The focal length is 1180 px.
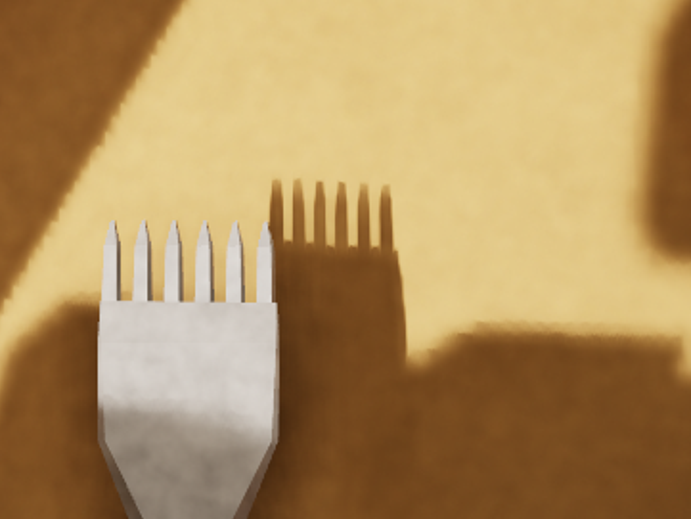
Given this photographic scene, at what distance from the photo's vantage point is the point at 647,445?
127mm

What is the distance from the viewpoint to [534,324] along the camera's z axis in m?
0.131

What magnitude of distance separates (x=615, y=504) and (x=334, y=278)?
0.039m

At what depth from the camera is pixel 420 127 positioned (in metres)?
0.137

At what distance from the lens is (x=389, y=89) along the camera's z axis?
138 millimetres

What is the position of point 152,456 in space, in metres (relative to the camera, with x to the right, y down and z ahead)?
(-0.017, 0.018, 0.105)

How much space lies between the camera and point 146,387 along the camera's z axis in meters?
0.106

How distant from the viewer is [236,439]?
0.106 meters

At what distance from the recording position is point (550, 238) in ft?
0.435

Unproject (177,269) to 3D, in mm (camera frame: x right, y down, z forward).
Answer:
(-16, 1, 111)

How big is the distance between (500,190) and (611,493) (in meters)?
0.035

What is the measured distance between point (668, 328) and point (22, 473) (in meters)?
0.075

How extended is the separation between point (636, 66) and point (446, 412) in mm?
44

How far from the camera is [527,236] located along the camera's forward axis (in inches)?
5.24

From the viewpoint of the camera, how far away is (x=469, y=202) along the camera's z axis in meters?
0.135

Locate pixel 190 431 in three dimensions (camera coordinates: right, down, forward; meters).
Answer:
(-0.014, 0.016, 0.106)

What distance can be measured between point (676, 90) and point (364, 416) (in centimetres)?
4.9
